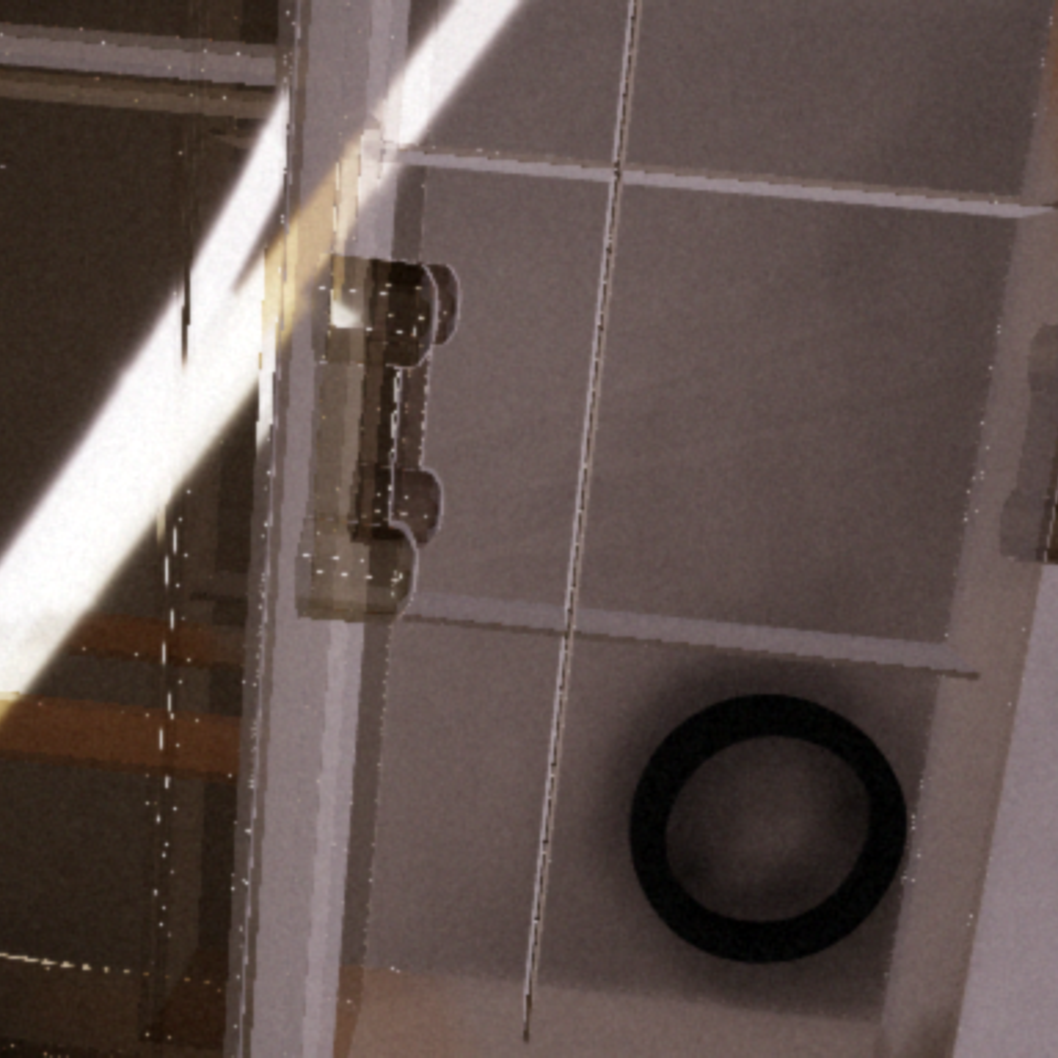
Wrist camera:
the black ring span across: 0.046 m.
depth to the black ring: 0.200 m.
